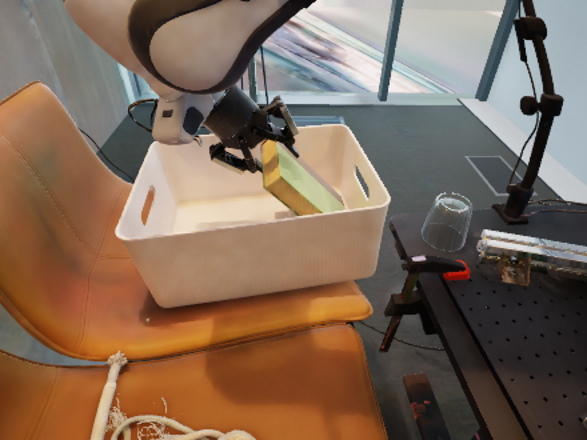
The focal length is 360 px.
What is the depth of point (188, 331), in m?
0.517
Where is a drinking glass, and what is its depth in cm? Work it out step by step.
Position in the image: (446, 214)
Opposite edges: (438, 249), (457, 193)
Size in pixels = sqrt((457 - 438)^2 + (249 - 193)^2) = 59 px
Actual size ≈ 10.1 cm
Depth = focal length * actual size / size in pixels = 360 * 10.1 / 59 = 61.6 cm
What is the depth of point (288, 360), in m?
0.489
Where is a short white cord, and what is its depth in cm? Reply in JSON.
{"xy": [200, 434], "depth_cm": 42.2}
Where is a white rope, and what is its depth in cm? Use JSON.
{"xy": [102, 419], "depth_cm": 42.6}
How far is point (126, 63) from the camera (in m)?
0.389
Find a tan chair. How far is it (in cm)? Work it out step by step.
Position in the image: (299, 416)
Opposite edges: (116, 388), (374, 388)
Size in pixels = 374 - 116 = 258 px
Actual size ≈ 33.5 cm
Depth = focal length * actual size / size in pixels = 360 * 33.5 / 258 = 46.7 cm
